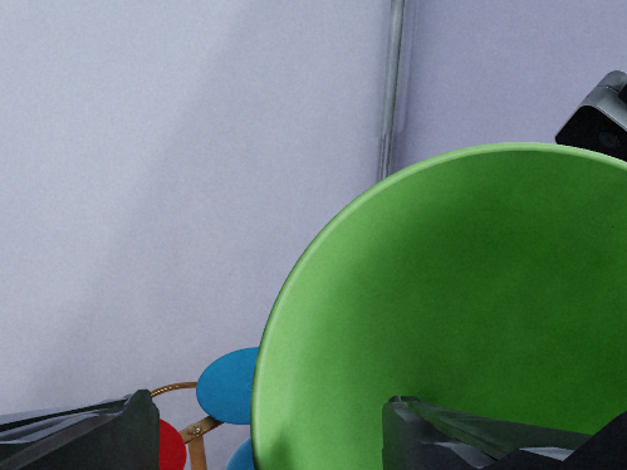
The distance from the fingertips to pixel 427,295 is 8 cm.
